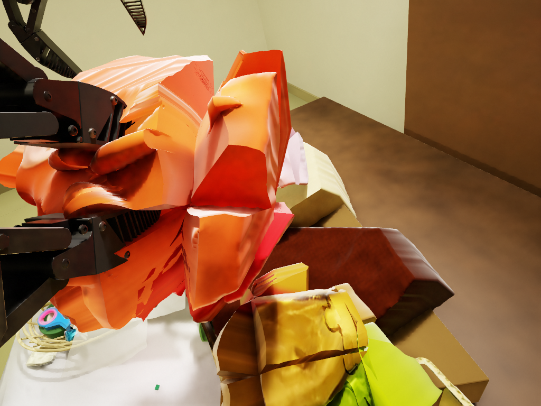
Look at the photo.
Hand cam up/down from the gripper axis for the blue handled scissors - Down
gripper line-up move for the open weave cane basket at 61,347 - Left: 25.3 centimeters and down: 24.7 centimeters
forward gap from the gripper tips along the approach axis to the blue handled scissors - 25.4 centimeters
forward distance from the fingertips along the approach axis to the open weave cane basket at 61,347 - 22.1 centimeters
